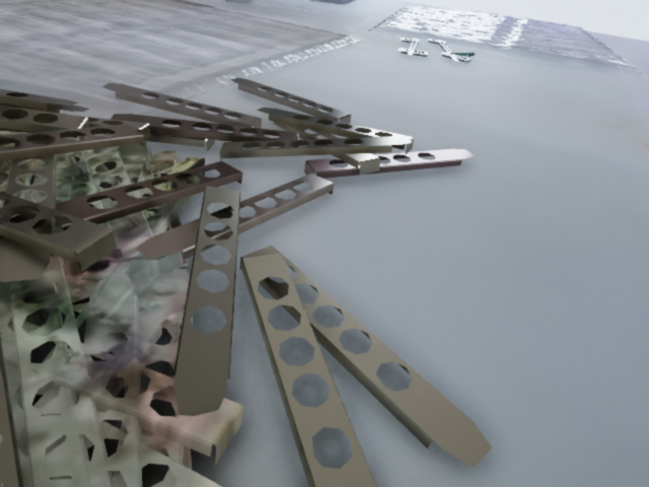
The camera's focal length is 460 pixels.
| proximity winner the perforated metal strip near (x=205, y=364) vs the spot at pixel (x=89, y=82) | the perforated metal strip near (x=205, y=364) |
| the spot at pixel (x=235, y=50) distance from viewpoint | 50 centimetres |
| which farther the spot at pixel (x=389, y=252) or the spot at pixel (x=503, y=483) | the spot at pixel (x=389, y=252) |
